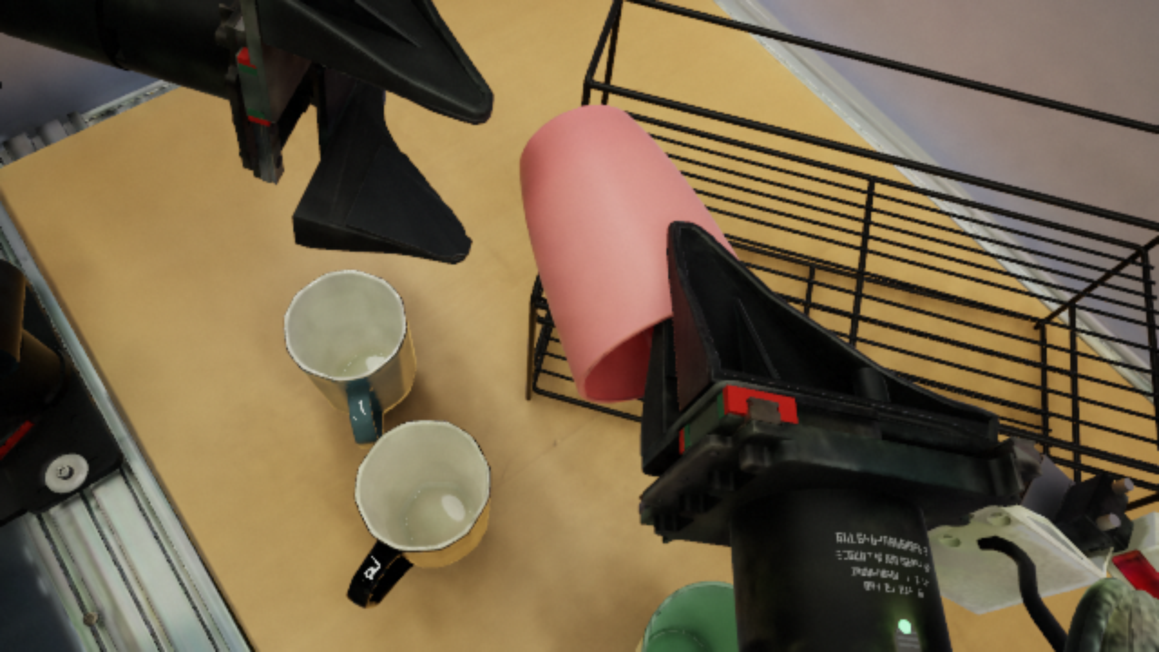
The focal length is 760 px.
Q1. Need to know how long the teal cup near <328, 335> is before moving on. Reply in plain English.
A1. My estimate is 4.3 inches.

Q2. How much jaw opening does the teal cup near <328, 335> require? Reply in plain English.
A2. 3.1 inches or so.

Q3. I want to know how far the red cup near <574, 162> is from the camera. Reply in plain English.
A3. Looks like 11.5 inches.

